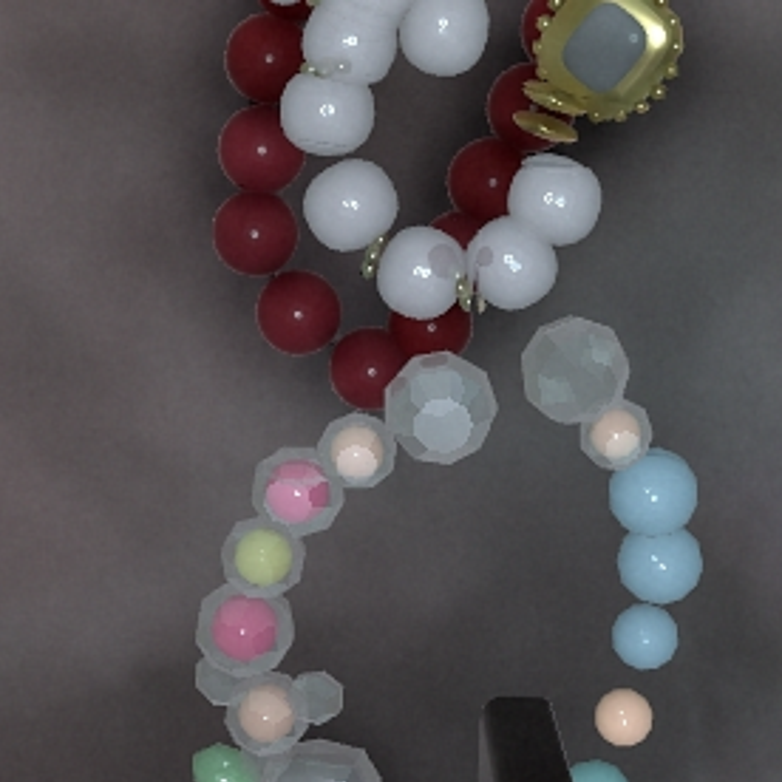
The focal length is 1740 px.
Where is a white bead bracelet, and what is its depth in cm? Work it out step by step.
Position in the image: (505, 245)
Endpoints: (320, 241), (589, 233)
Size in pixels = √((589 - 320)² + (241 - 233)²) = 269 px
Real size ≈ 3.0 cm
Depth = focal length · real size / size in pixels = 1740 · 3.0 / 269 = 19.4 cm
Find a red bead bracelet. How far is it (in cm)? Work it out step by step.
Position in the image: (276, 35)
Endpoints: (253, 14), (285, 354)
Size in pixels = √((285 - 253)² + (354 - 14)²) = 342 px
Real size ≈ 3.8 cm
Depth = focal length · real size / size in pixels = 1740 · 3.8 / 342 = 19.3 cm
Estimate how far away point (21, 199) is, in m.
0.21
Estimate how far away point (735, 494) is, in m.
0.22
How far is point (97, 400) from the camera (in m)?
0.21
